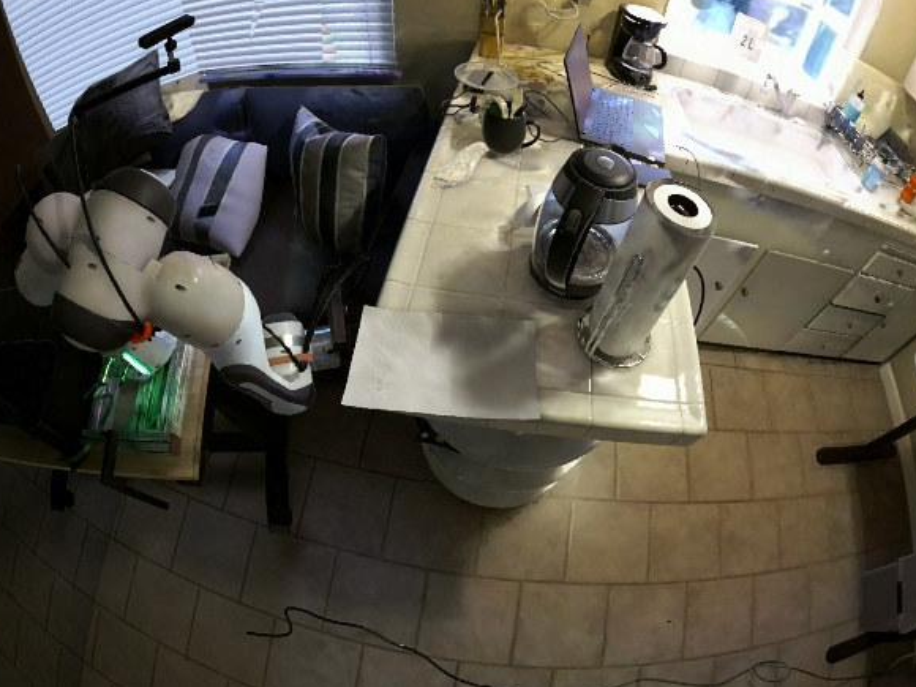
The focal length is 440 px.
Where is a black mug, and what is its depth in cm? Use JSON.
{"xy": [507, 141], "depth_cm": 92.9}
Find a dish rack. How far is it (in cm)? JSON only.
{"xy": [859, 146], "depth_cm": 114.7}
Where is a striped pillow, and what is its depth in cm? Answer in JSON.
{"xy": [354, 169], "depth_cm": 120.0}
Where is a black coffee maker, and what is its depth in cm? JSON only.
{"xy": [638, 26], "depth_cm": 114.9}
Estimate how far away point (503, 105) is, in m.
0.923
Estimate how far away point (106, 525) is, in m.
1.097
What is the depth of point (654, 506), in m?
1.374
